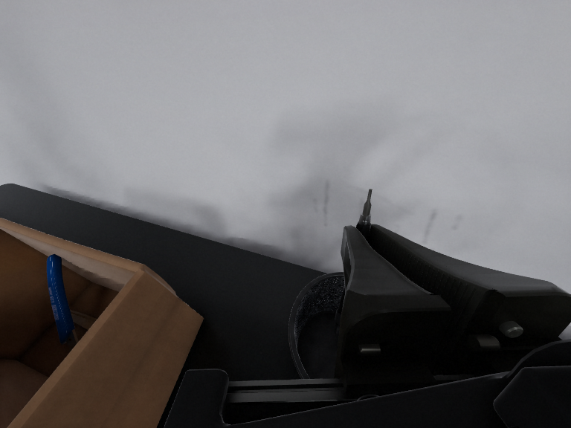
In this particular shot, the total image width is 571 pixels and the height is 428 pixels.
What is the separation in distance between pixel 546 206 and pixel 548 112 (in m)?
0.080

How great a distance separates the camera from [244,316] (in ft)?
0.777

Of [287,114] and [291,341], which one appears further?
[287,114]

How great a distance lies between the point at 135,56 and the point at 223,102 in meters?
0.085

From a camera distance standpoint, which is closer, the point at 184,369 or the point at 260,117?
the point at 260,117

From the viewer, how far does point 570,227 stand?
0.497 feet

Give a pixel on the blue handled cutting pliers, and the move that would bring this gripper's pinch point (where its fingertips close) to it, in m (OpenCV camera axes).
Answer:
(56, 278), offset (-0.272, 0.049, 0.071)

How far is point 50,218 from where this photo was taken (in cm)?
37.2

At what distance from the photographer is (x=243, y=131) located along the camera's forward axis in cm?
18.6

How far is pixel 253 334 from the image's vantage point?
22.3 cm

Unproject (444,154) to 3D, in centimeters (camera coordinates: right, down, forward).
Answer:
(12.0, -4.4, 14.4)

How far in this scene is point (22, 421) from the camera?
0.088m

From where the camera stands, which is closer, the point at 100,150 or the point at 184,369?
the point at 184,369

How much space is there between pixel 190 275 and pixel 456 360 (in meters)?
0.293

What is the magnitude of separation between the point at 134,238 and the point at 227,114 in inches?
11.30

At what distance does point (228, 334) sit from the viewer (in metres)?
0.225

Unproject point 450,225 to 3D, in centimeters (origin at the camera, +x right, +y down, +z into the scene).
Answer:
(15.9, 1.1, 18.6)

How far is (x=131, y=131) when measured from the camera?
0.238 m
